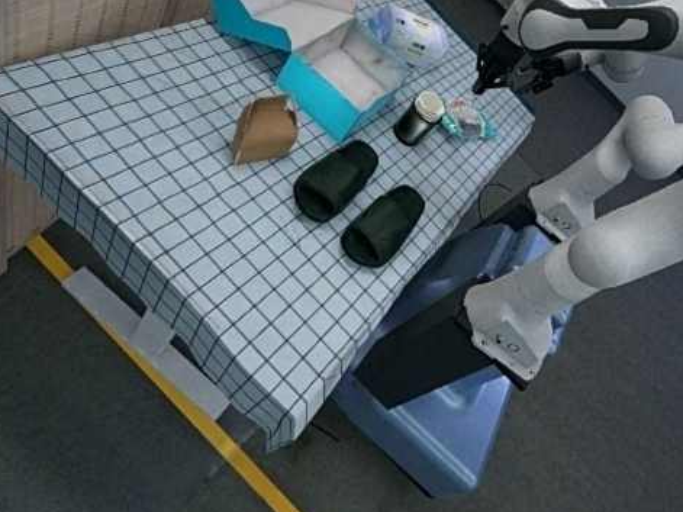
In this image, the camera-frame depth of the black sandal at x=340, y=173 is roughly 95.8 cm.
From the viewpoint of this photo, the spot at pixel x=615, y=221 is 71.9 cm away.
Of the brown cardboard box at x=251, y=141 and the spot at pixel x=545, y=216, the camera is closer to the brown cardboard box at x=251, y=141.
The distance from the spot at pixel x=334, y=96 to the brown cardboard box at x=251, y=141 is 23.4 cm.
